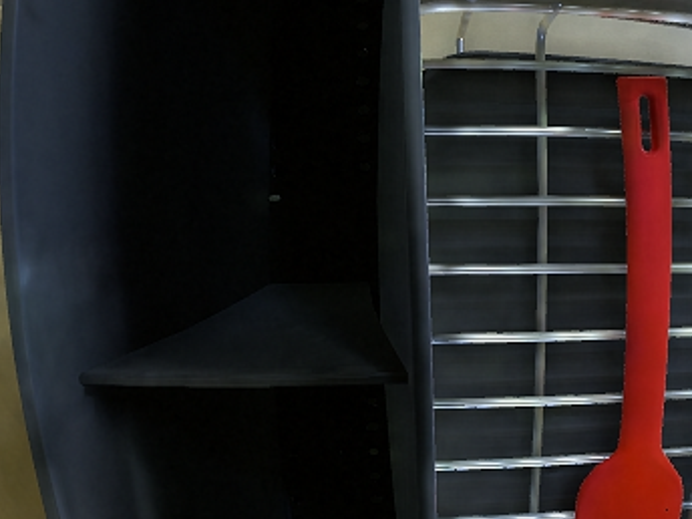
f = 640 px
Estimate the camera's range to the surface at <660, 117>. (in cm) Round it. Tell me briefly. The z-distance from the camera to the surface at <660, 117> is 25 cm.
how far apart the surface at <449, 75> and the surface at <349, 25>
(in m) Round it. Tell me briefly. The distance of the surface at <449, 75> from the surface at <349, 25> is about 0.14 m.
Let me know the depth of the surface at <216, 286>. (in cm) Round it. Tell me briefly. The range from the camera to the surface at <216, 286> is 13 cm.
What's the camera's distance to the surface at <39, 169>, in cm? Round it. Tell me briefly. Looking through the camera, the surface at <39, 169> is about 8 cm away.
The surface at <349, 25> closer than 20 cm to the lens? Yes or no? yes
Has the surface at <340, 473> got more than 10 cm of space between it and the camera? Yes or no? yes
